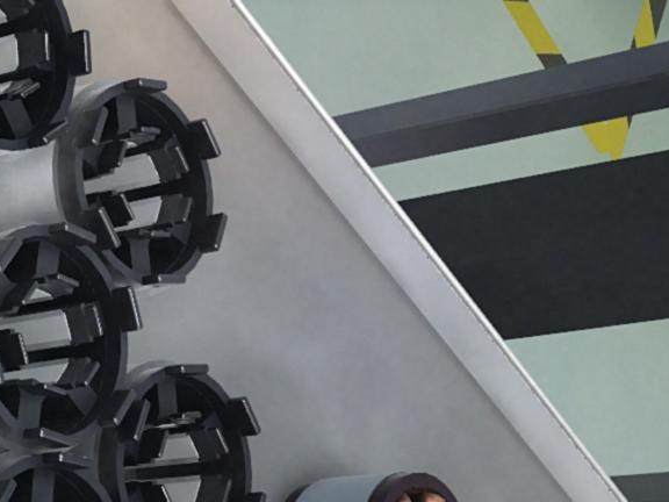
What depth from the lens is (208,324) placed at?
0.35 meters

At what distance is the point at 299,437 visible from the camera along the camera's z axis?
36.6cm

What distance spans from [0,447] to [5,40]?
0.06 metres

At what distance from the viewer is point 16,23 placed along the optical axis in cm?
29.5

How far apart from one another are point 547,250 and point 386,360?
502 millimetres

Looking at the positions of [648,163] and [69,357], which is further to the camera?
[648,163]

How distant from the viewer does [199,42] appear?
35.8 cm

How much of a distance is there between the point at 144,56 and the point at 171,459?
0.08 m

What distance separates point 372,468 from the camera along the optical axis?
15.14 inches

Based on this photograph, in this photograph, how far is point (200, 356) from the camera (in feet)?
1.13

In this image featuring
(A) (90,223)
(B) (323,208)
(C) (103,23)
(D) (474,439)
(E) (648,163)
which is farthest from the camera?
(E) (648,163)

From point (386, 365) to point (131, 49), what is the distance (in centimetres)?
9.3

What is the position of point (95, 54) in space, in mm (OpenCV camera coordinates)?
(-42, -35, 333)

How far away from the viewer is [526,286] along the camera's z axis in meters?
0.91

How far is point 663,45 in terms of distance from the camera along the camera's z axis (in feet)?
3.79

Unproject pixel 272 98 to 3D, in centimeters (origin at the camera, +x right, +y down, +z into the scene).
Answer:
(-1.2, -3.0, 36.6)

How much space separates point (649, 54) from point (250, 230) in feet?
2.72

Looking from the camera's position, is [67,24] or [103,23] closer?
[67,24]

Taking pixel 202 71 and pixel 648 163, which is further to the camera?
pixel 648 163

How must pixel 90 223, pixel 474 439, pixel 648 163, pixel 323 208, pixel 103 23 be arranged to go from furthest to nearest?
1. pixel 648 163
2. pixel 474 439
3. pixel 323 208
4. pixel 103 23
5. pixel 90 223

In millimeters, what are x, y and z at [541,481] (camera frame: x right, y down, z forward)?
(48, 54, 440)

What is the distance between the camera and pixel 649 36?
2.47m
